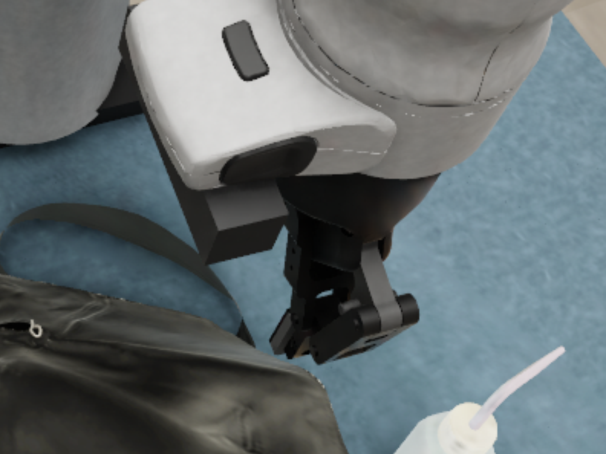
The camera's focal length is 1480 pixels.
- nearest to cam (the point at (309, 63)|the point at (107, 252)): The point at (309, 63).
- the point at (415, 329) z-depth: 39.5 in.
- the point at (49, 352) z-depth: 33.6 in.
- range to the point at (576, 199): 43.3 in.
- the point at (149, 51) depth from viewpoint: 18.6 in.
